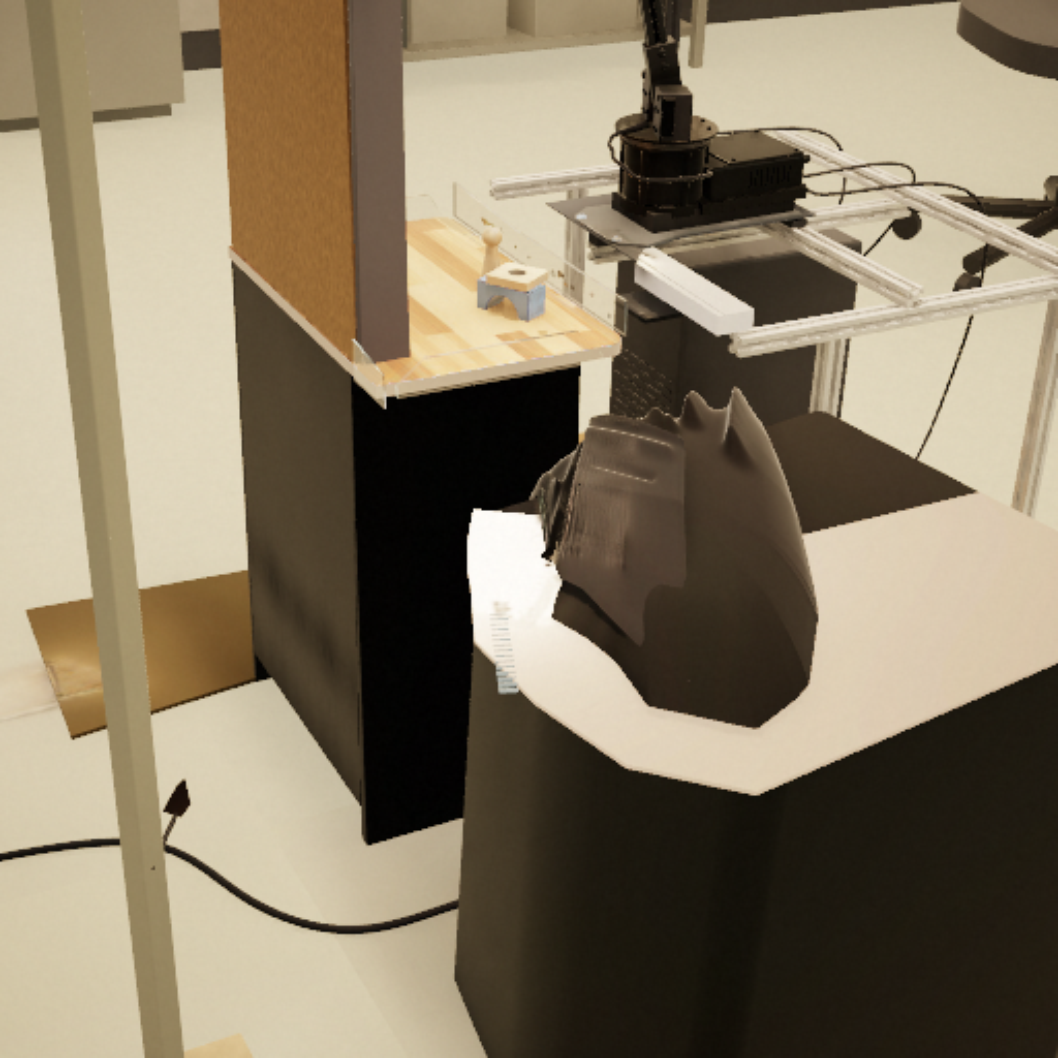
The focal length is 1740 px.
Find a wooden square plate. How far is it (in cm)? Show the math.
Pixel: (519, 275)
Endpoints: (491, 271), (543, 282)
Apparent size = sqrt((543 - 491)^2 + (282 - 271)^2) = 53 px
Real size: about 5.1 cm
Depth = focal length * real size / apparent size = 1740 * 5.1 / 53 = 167.4 cm
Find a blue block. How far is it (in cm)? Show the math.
Pixel: (532, 298)
Endpoints: (477, 296), (545, 304)
Apparent size = sqrt((545 - 477)^2 + (304 - 296)^2) = 68 px
Real size: about 6.6 cm
Depth = focal length * real size / apparent size = 1740 * 6.6 / 68 = 168.9 cm
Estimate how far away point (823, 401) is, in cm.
173.4
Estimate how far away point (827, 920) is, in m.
1.22
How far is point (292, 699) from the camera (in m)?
1.94
